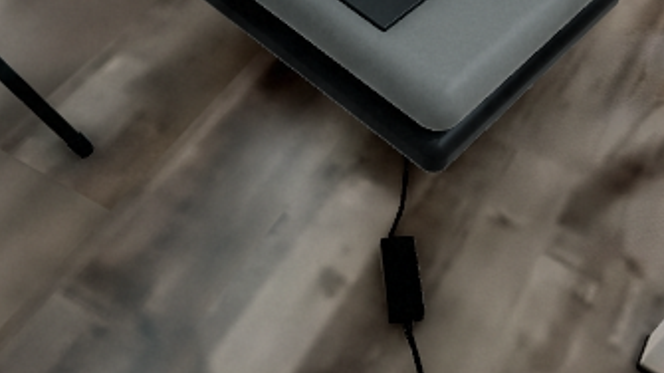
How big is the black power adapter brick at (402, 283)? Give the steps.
Real size: about 11.5 cm
Opposite edges: (396, 236), (407, 321)
Size in pixels = sqrt((407 - 396)^2 + (321 - 236)^2) = 86 px
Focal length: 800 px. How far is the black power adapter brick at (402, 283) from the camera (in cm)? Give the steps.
Distance = focal length * real size / size in pixels = 800 * 11.5 / 86 = 107.0 cm
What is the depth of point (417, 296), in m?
1.02
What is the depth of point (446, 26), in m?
1.04
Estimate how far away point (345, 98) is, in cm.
109.3
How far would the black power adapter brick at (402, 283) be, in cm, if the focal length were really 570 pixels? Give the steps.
Distance = focal length * real size / size in pixels = 570 * 11.5 / 86 = 76.2 cm
